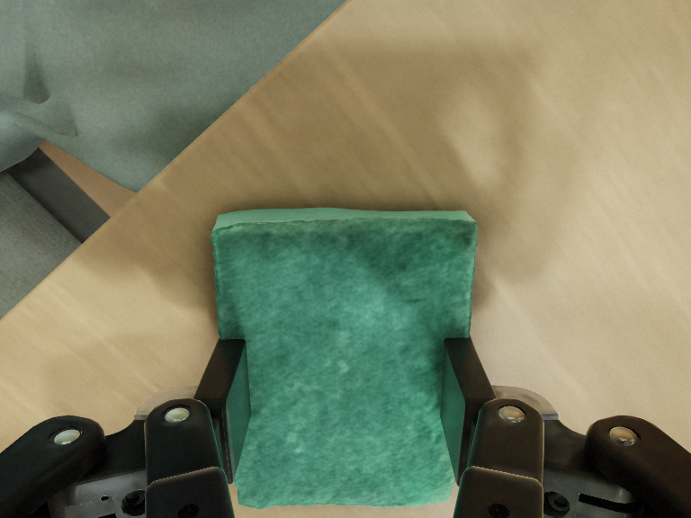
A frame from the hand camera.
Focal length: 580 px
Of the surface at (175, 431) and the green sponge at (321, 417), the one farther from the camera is the green sponge at (321, 417).
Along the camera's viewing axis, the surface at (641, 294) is 15.2 centimetres out.
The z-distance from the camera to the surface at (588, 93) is 13.4 centimetres.
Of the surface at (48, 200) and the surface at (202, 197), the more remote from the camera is the surface at (48, 200).
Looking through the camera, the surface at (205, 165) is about 14.1 centimetres away.
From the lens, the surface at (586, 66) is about 13.2 centimetres away.
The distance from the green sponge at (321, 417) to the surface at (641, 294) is 8.9 centimetres.
